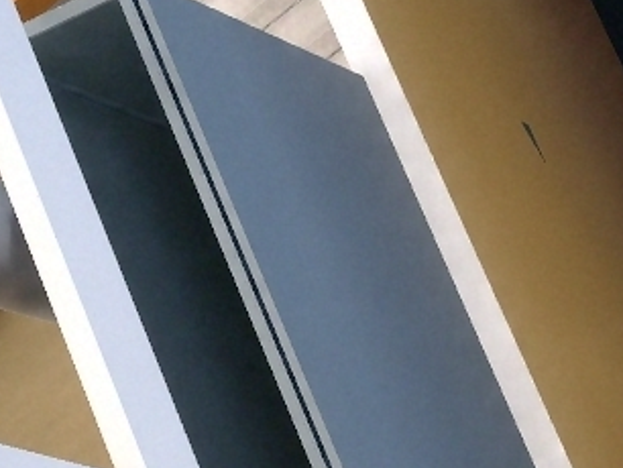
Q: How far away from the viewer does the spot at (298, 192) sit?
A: It's 95.0 cm away.
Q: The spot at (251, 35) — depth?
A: Somewhere near 97.7 cm.
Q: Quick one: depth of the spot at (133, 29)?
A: Close to 95.2 cm.
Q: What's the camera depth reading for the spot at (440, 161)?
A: Roughly 99.1 cm.
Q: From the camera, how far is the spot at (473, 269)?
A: Close to 97.6 cm.
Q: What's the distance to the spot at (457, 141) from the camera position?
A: About 100.3 cm.
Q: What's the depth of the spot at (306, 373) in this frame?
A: Approximately 90.7 cm.
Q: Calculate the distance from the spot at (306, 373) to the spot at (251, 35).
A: 9.7 cm or so.
